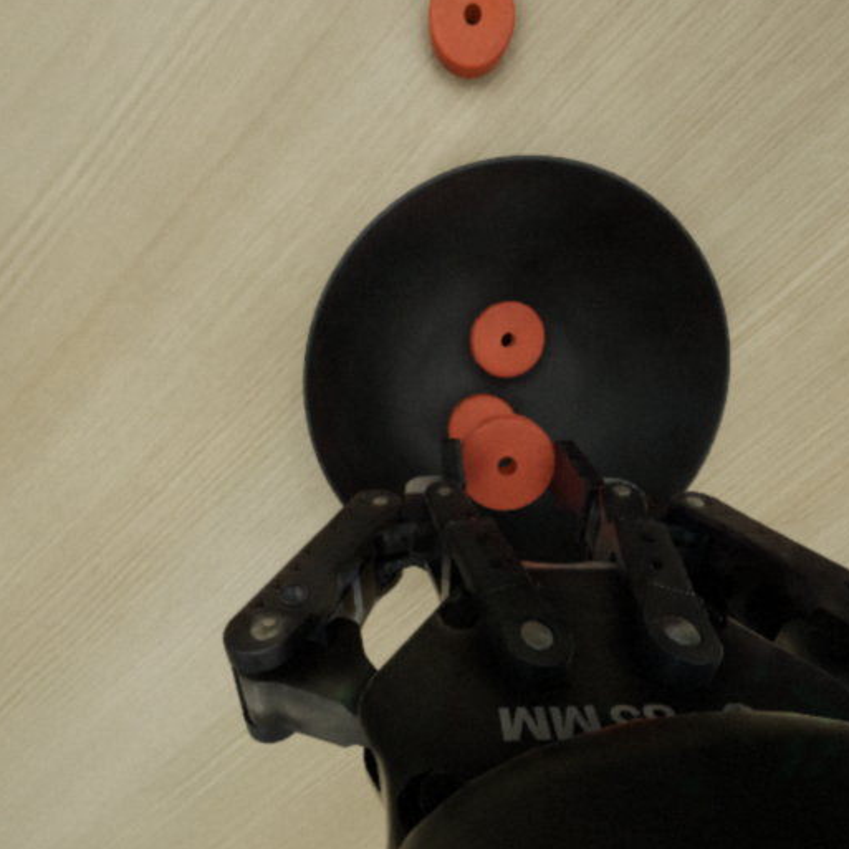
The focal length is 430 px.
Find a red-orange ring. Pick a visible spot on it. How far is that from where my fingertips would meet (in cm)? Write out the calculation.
Where the fingertips would meet: pixel (504, 461), depth ≈ 17.2 cm
Red-orange ring: pixel (528, 475), depth ≈ 16.6 cm
Forward = object depth - fingertip depth = 16.6 - 17.2 = -0.6 cm
Right of the fingertips ≈ 0.9 cm
Down from the fingertips ≈ 0.6 cm
Distance = √(forward² + right² + down²) = √((-0.6)² + 0.9² + 0.6²) = 1.2 cm
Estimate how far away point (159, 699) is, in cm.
29.5
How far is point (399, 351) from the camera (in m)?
0.226
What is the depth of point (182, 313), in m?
0.223
